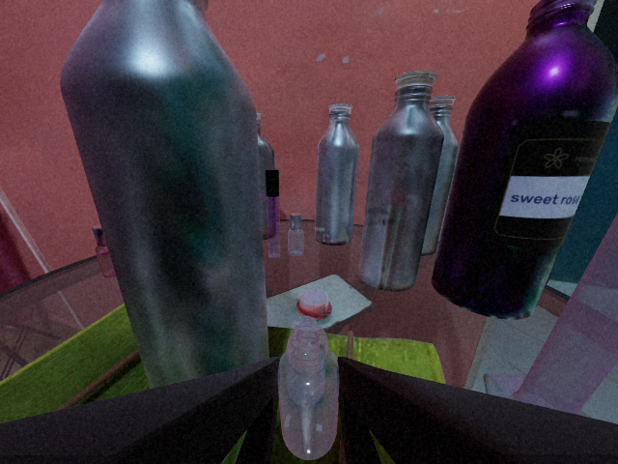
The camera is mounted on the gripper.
Q: So how far away from us is the point at <248, 154> in this picture?
A: It's roughly 8.7 centimeters from the lens.
Q: What's the distance to the point at <1, 276> from the camera position?
A: Around 97.0 centimeters.
Q: How far do you reckon the aluminium bottle at <198, 141> is from the large purple bottle at <492, 263>?
A: That's roughly 23.8 centimeters.
